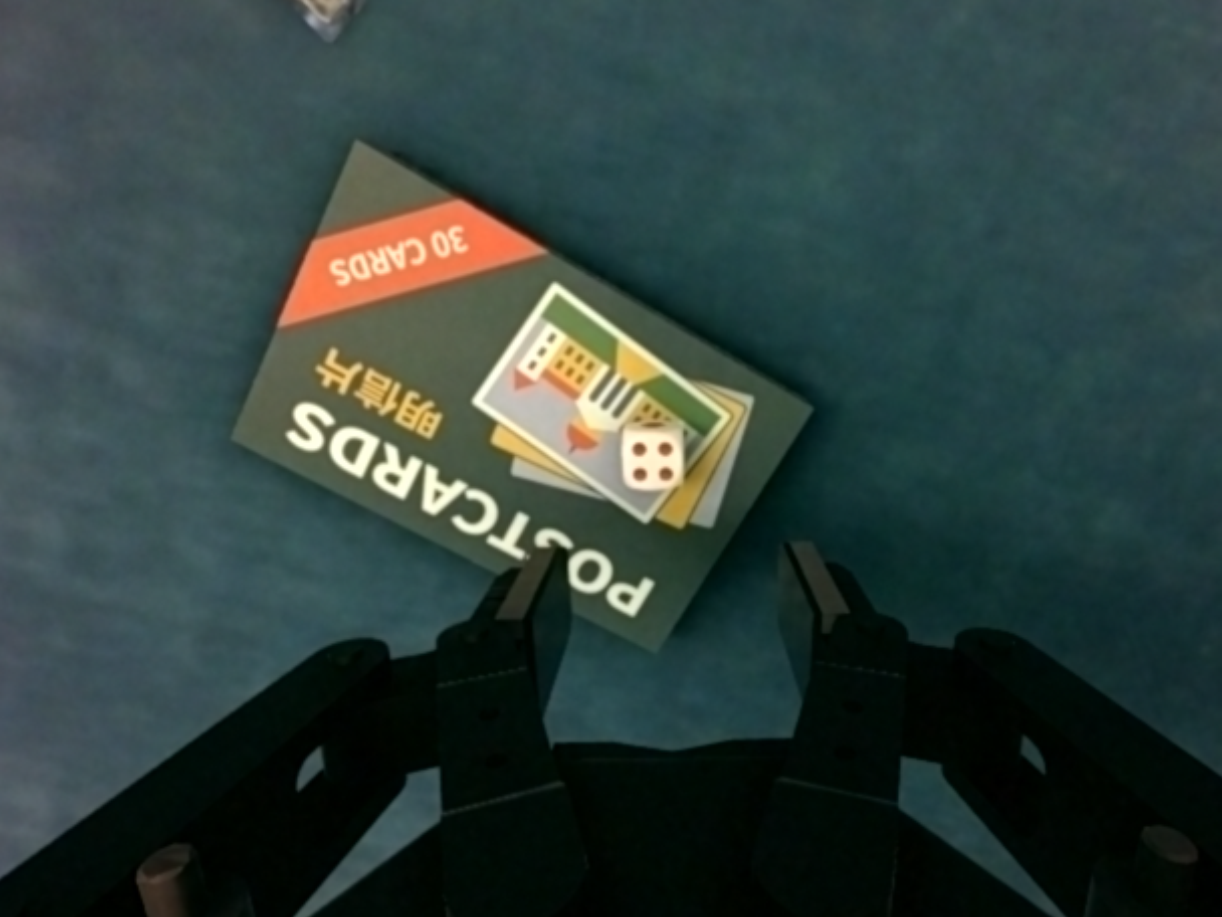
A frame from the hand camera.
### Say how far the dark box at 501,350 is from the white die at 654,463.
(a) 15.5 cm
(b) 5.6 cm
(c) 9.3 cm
(b) 5.6 cm

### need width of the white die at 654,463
1.7 cm

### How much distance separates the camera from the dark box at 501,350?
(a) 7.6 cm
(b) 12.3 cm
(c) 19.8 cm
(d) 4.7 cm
(c) 19.8 cm

